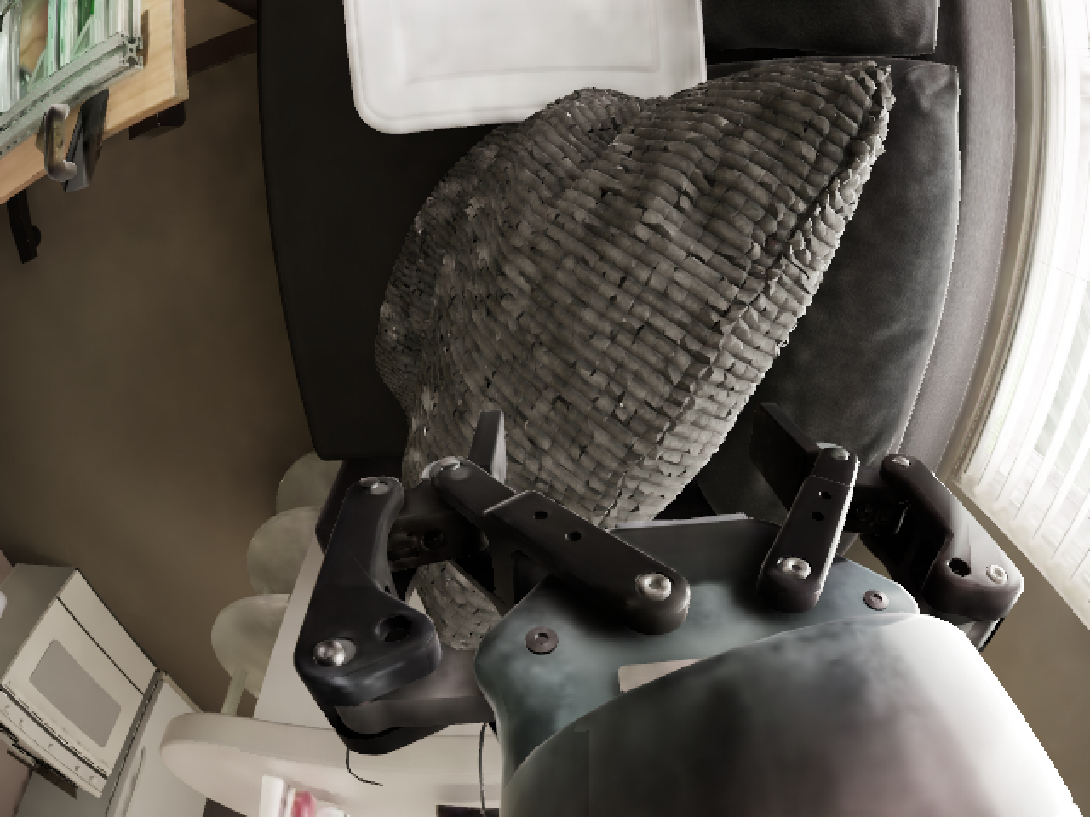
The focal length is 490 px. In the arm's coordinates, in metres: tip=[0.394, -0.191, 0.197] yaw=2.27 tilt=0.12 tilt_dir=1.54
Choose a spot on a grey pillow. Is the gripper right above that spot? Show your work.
Grey pillow: at (695, 237)
Spot straight below the gripper: (566, 301)
Error right in the image ~ 0.074 m
Error up in the image ~ 0.045 m
Image right, in the arm's axes = (cos(yaw), sin(yaw)) = (cos(2.27), sin(2.27)) = (-0.644, 0.765)
Image up, in the arm's axes = (-sin(yaw), cos(yaw)) = (-0.765, -0.644)
Move = error right * image right + error up * image up = 0.074 * (-0.644, 0.765) + 0.045 * (-0.765, -0.644) = (-0.082, 0.028) m
Goal = tip + move = (0.394, -0.191) + (-0.082, 0.028) = (0.312, -0.163) m
Length of the move = sqrt((-0.082)**2 + 0.028**2) = 0.087 m
Lined up (within 0.02 m)? 0.087 >= 0.02, so no
